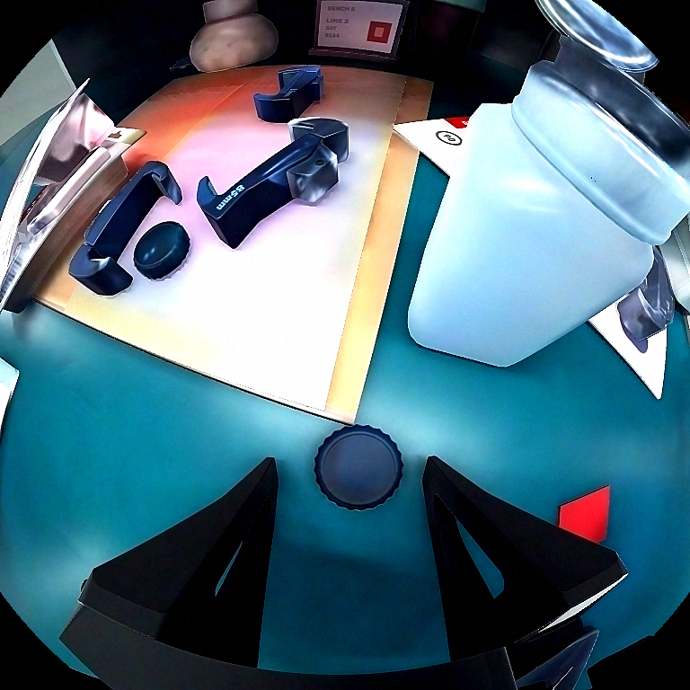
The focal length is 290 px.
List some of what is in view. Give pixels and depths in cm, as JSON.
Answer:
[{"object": "package", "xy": [104, 126], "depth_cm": 11.9}, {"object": "dark blue knob", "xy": [362, 454], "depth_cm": 9.8}]

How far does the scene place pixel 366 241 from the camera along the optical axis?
0.137m

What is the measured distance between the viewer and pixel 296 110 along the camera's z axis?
0.162 meters

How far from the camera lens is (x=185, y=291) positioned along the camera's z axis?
12.4 centimetres

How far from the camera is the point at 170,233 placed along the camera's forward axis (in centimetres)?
12.2

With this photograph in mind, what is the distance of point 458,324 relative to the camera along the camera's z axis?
0.095m

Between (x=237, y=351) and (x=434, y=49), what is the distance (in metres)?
0.402

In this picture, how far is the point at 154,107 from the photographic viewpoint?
212mm

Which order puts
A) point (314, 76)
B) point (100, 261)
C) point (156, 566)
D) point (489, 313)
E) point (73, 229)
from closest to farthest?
1. point (156, 566)
2. point (489, 313)
3. point (100, 261)
4. point (73, 229)
5. point (314, 76)

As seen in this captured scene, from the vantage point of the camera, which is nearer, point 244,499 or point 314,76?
point 244,499

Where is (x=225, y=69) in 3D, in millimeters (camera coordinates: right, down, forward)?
(-158, -362, 239)

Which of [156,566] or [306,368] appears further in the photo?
[306,368]

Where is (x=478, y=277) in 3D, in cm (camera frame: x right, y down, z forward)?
(3.5, -1.8, 6.9)

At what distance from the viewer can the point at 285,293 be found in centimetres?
12.2

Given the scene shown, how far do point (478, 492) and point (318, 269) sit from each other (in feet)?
0.347

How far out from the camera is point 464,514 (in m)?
0.066

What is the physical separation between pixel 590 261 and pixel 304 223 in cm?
12.3

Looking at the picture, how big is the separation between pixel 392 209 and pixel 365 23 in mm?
315
